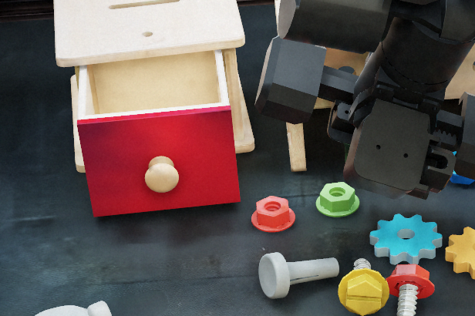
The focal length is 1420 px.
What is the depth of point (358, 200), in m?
1.121
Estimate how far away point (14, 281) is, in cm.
106.3
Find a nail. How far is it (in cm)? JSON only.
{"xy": [274, 264], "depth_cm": 101.2}
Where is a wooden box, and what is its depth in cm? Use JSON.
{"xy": [136, 113], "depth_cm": 106.6}
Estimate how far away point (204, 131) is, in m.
1.073
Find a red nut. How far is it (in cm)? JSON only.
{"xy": [271, 207], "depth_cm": 111.0}
